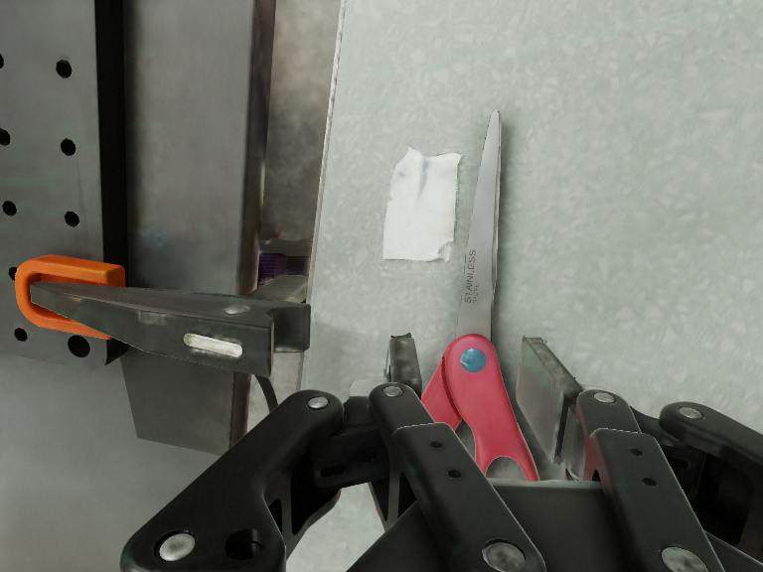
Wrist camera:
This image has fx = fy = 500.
Input: Gripper aimed at the red scissors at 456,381, within 3 centimetres? Format: JSON
Output: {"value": true}
Input: Gripper aimed at the spot at 637,389, within 3.7 centimetres? Format: JSON
Output: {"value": false}
Input: Gripper aimed at the spot at 731,359, within 5 centimetres? Format: JSON
Output: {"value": false}
Input: right shift needed to reach the spot at 45,558? Format: JSON
Output: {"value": false}
Input: would 7 centimetres of forward travel leave the gripper short of the spot at 45,558
Format: JSON
Output: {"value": false}
Input: how far forward must the claw go to be level with the red scissors
Report lengths in centimetres. Format: JSON
Output: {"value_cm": 1.6}
Input: Gripper vs the spot at 45,558 in the camera picture: move up or move down to point straight at it? Format: JSON
Output: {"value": "down"}
